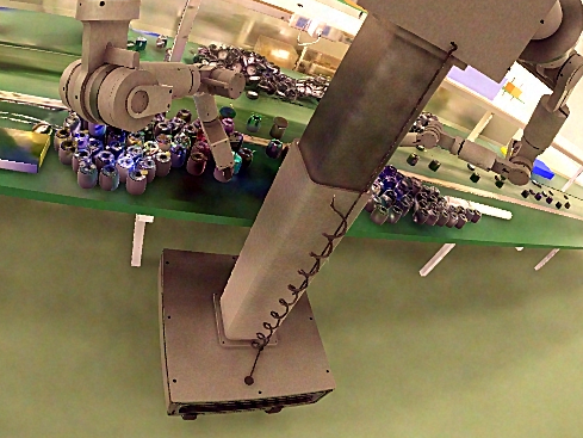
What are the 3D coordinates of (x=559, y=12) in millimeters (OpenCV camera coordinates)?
(497, -392, 467)

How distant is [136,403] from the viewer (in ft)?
3.745

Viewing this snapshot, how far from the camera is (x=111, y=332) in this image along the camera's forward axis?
50.89 inches

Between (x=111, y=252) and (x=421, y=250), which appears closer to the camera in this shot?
(x=111, y=252)

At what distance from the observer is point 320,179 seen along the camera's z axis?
0.653 m

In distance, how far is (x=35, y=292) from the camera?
1235mm

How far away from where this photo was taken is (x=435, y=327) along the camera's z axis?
6.566 feet

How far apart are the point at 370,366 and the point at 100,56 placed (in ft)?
5.524

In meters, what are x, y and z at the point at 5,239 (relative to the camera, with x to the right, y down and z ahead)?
(-1.319, 0.115, 1.306)

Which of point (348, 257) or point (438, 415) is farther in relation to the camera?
point (348, 257)

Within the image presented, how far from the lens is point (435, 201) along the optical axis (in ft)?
4.465

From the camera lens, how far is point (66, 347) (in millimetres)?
1159

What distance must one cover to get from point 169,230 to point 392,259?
1.407 m

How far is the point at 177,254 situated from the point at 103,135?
0.481 m

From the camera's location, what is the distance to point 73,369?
1.118m

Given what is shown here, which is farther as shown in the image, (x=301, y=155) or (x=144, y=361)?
(x=144, y=361)

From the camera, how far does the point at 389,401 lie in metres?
1.534

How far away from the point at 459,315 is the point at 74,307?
2194 millimetres

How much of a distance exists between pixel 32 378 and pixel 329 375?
1.083 m

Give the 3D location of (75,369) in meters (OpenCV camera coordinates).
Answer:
(-0.824, 0.563, 1.123)

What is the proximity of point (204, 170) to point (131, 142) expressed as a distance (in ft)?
0.744

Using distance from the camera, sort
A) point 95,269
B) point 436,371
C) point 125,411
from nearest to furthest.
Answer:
point 125,411 < point 95,269 < point 436,371

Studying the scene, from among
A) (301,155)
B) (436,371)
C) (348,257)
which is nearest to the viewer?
(301,155)
